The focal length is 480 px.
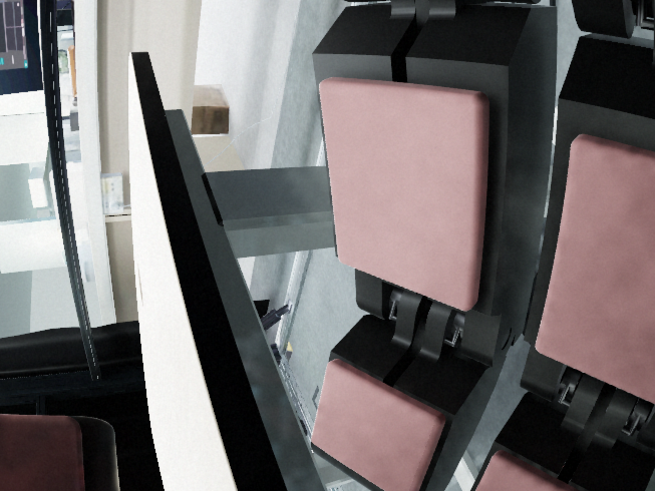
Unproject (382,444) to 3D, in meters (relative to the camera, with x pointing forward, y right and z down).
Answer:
(0.076, 0.010, 0.033)

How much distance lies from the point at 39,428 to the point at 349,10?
8.5 centimetres

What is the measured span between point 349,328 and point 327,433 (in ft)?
4.459

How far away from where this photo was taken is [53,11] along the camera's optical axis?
0.813m

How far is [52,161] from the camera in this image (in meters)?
1.038

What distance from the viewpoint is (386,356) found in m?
0.082

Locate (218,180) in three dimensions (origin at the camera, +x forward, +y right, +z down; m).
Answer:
(0.333, -0.078, -0.046)

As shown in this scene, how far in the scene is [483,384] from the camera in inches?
3.05

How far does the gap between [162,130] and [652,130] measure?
29.5cm

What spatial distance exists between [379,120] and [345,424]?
0.052 meters

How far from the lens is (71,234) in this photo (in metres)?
1.200

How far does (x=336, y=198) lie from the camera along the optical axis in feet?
0.228

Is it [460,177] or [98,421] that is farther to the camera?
[98,421]

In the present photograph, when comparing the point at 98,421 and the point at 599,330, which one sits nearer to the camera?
the point at 599,330

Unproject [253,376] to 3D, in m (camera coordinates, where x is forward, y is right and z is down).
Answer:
(0.226, -0.035, 0.064)

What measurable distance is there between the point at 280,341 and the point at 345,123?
194.7 centimetres

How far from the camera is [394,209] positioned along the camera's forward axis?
6.3 centimetres

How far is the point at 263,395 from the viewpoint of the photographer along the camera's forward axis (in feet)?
0.719

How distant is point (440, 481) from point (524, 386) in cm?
2.4

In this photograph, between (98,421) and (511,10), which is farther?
(98,421)

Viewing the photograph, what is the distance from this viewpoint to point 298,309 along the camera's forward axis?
1788 mm
